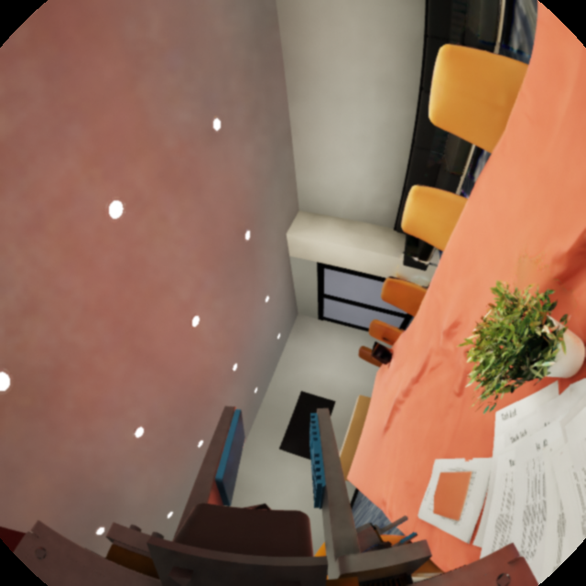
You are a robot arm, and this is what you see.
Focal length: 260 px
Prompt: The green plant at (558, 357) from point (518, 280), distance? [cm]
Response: ~26.4 cm

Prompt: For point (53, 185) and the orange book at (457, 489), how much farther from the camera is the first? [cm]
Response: ~44.2 cm

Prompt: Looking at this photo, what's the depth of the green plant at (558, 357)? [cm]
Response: ~24.8 cm

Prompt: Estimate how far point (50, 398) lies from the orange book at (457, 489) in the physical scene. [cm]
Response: ~209.2 cm

